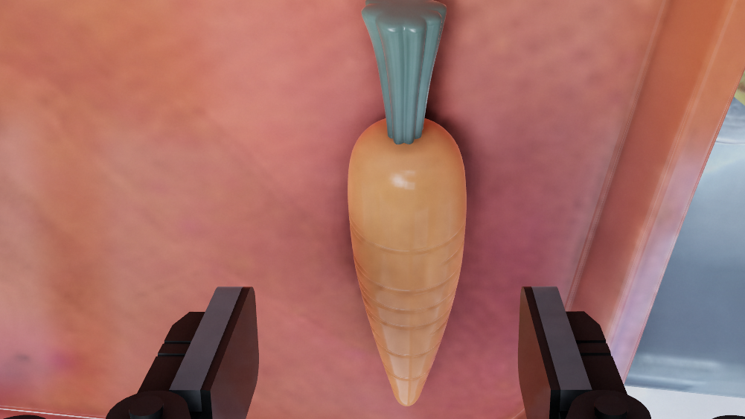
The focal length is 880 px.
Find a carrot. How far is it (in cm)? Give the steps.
Pixel: (387, 238)
Endpoints: (347, 199), (466, 199)
Size in pixels = 466 - 347 = 119 px
Actual size ≈ 2.9 cm
Distance from the camera = focal length * actual size / size in pixels = 880 * 2.9 / 119 = 21.4 cm
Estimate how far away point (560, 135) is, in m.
0.231
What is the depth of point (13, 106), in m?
0.226
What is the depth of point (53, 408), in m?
0.288
